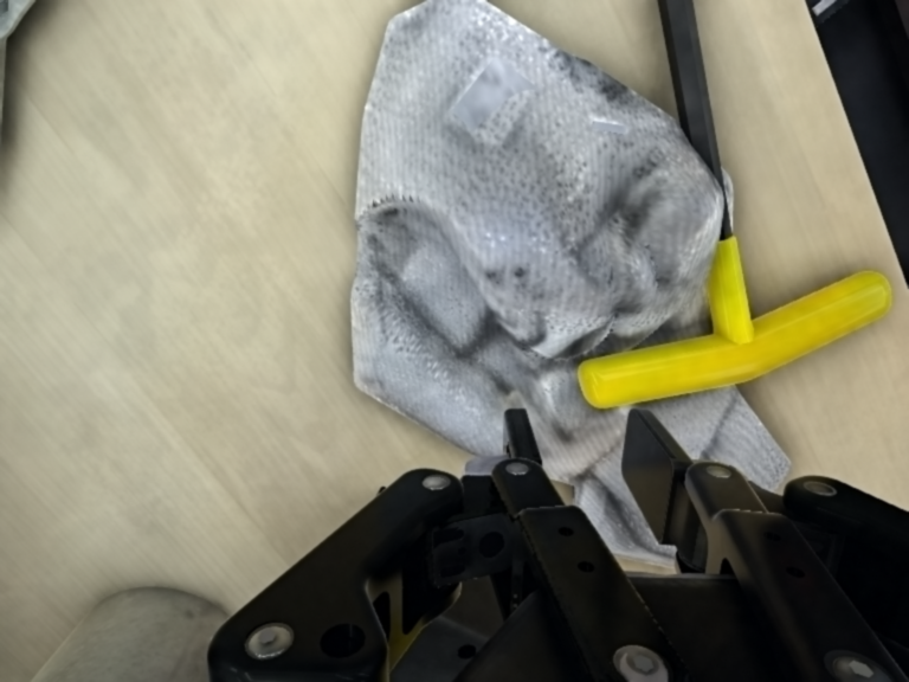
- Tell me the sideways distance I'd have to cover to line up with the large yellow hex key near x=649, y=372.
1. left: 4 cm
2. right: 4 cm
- 2
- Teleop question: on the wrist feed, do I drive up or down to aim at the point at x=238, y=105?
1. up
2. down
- 1
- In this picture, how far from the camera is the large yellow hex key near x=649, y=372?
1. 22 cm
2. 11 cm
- 1
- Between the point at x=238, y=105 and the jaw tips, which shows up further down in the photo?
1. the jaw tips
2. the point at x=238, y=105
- 1
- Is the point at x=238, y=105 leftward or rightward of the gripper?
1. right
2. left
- 2
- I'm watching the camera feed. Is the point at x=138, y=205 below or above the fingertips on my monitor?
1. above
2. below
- 1
